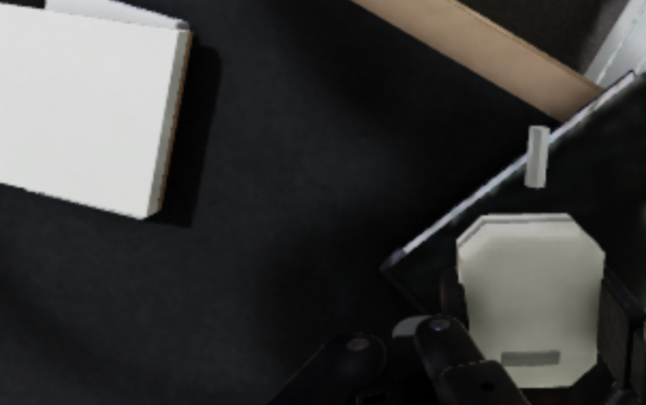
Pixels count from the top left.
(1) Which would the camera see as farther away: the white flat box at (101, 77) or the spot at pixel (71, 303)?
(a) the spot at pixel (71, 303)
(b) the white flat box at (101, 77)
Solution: (a)
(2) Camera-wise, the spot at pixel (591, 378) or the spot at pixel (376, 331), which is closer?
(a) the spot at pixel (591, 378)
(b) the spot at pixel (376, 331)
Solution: (a)
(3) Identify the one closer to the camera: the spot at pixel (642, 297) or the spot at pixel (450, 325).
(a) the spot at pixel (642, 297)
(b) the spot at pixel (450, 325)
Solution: (b)
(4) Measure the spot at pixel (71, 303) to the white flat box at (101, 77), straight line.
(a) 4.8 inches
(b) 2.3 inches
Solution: (a)
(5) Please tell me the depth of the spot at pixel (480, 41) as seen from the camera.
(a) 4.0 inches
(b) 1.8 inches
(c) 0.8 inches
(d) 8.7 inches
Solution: (d)
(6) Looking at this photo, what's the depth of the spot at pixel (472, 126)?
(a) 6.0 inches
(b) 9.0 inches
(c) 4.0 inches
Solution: (b)
